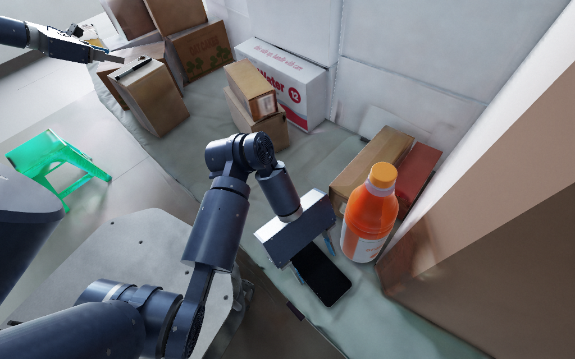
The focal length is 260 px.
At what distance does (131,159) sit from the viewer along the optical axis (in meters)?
1.593

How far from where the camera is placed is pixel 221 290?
711mm

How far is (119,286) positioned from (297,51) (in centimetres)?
74.2

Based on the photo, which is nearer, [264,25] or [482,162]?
[482,162]

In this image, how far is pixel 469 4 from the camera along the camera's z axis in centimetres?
48.5

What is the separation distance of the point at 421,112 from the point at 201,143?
669 mm

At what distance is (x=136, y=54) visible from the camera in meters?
0.955

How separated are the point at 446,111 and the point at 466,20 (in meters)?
0.194

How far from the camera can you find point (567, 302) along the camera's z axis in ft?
0.906

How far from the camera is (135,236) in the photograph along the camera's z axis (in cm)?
83.0

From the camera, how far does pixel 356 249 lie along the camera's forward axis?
1.805ft

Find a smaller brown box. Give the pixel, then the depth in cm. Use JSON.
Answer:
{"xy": [243, 74], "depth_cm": 72.5}

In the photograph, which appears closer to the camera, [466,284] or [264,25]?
[466,284]

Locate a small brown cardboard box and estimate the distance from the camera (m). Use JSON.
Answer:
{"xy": [145, 90], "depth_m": 0.805}

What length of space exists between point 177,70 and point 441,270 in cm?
111.8

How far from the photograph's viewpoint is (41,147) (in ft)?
4.257

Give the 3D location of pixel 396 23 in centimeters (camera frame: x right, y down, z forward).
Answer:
(24.2, -34.7, 58.9)

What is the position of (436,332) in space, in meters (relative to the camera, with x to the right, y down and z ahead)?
(0.293, 0.303, 0.522)

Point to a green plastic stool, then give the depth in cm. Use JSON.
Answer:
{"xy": [48, 154], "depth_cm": 126.2}

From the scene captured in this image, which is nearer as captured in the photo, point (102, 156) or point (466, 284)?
point (466, 284)
